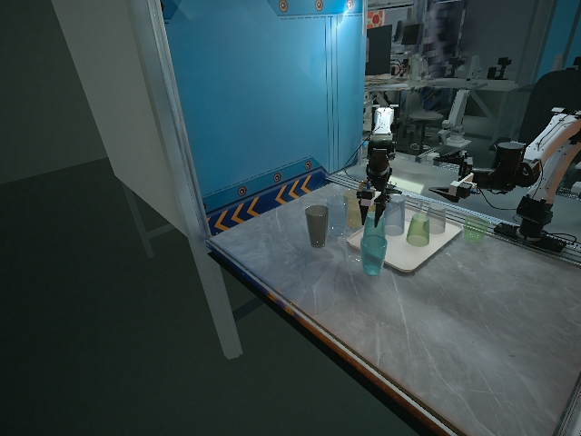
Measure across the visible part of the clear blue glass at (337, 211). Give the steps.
True size ≈ 15.2 cm
Endpoints: (337, 195), (337, 235)
Size in the image = 235 - 195 = 40 px
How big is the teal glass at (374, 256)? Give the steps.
True size ≈ 12.9 cm
Endpoints: (374, 234), (374, 275)
Size in the image = 275 - 234 = 41 px
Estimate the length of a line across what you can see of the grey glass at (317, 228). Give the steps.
True size ≈ 15.5 cm
Endpoints: (317, 204), (317, 247)
Size in the image = 247 - 204 = 43 px
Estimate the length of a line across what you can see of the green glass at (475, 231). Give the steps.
True size ≈ 10.3 cm
Endpoints: (475, 244), (477, 215)
Size in the image = √((477 - 475)² + (244 - 215)²) = 29 px
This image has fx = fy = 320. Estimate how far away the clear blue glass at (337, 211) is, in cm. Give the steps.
Depth = focal length × true size / size in the image = 320 × 15.2 / 40 = 121.6 cm
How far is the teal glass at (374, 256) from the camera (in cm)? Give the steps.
Depth = focal length × true size / size in the image = 320 × 12.9 / 41 = 100.7 cm
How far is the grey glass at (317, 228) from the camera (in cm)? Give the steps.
Depth = focal length × true size / size in the image = 320 × 15.5 / 43 = 115.3 cm
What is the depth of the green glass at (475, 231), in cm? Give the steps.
Depth = focal length × true size / size in the image = 320 × 10.3 / 29 = 113.7 cm
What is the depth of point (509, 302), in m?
0.884
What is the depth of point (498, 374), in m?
0.704
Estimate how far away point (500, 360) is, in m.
0.733
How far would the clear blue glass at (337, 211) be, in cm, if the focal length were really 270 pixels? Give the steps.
Depth = focal length × true size / size in the image = 270 × 15.2 / 40 = 102.6 cm
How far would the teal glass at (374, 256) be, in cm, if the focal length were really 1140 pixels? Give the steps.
Depth = focal length × true size / size in the image = 1140 × 12.9 / 41 = 358.7 cm
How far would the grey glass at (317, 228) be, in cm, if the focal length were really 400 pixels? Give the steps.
Depth = focal length × true size / size in the image = 400 × 15.5 / 43 = 144.2 cm
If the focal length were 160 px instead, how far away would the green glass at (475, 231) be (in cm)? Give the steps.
Depth = focal length × true size / size in the image = 160 × 10.3 / 29 = 56.8 cm
